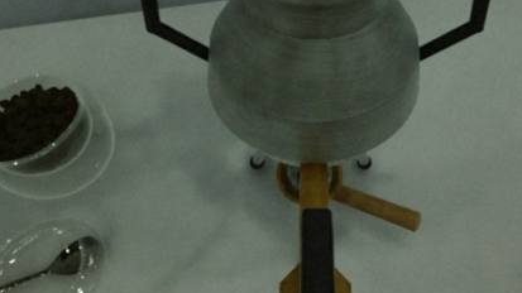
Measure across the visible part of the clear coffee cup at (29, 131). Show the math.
Physical size ≈ 10.1 cm
Edges: (26, 196), (33, 73)
Size in pixels = √((33 − 26)² + (196 − 73)²) = 123 px
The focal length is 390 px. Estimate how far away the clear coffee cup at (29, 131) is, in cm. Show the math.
Depth = focal length × physical size ÷ size in pixels = 390 × 10.1 ÷ 123 = 32.0 cm
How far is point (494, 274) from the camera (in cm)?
30.8
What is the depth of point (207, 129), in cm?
39.0
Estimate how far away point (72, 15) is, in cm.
49.8
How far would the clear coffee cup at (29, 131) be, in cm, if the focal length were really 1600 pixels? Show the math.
Depth = focal length × physical size ÷ size in pixels = 1600 × 10.1 ÷ 123 = 131.4 cm
